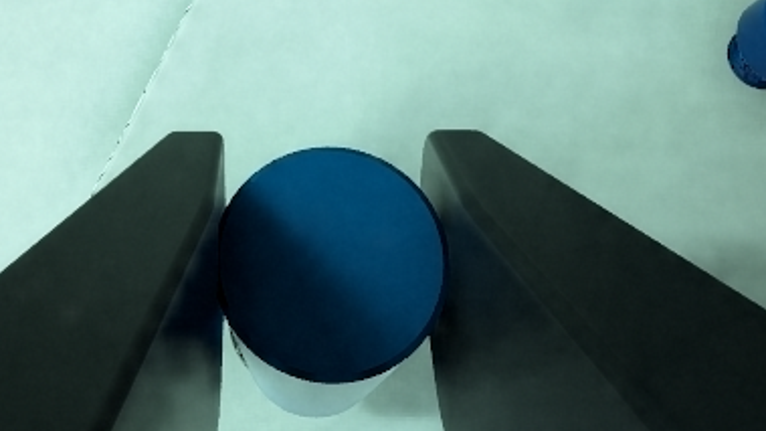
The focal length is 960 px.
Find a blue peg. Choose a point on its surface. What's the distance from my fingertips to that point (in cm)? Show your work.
Where the fingertips would meet: at (306, 192), depth ≈ 7.6 cm
Blue peg: at (322, 318), depth ≈ 6.2 cm
Forward = object depth − fingertip depth = 6.2 − 7.6 = -1.4 cm
Right of the fingertips ≈ 0.0 cm
Down from the fingertips ≈ 0.6 cm
Straight-line distance = √(forward² + right² + down²) = √((-1.4)² + 0.0² + 0.6²) = 1.5 cm
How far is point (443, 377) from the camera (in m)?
0.065
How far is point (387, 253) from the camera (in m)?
0.063
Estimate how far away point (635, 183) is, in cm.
12.6
